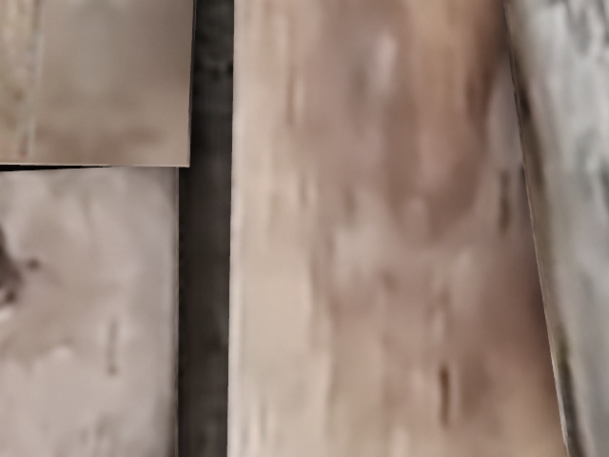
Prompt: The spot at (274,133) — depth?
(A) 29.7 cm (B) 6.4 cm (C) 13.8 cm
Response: C

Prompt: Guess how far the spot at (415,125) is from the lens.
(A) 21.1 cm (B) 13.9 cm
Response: B

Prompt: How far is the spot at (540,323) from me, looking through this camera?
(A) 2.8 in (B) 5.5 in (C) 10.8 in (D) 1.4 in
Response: B

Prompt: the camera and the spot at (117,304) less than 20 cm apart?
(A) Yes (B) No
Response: A

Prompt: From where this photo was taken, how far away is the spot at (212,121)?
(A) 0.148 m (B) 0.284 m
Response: A

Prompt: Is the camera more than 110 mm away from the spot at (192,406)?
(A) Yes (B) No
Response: A

